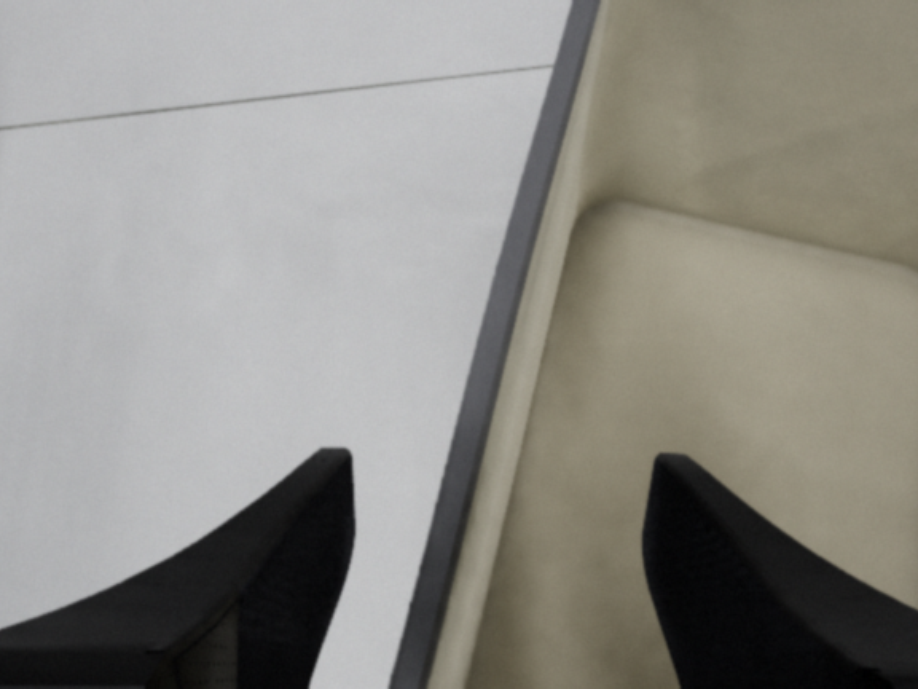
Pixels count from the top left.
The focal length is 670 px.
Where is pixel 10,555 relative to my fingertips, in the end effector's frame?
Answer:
left: 24.6 cm / down: 14.8 cm / forward: 15.6 cm
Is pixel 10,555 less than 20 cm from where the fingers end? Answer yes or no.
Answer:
no
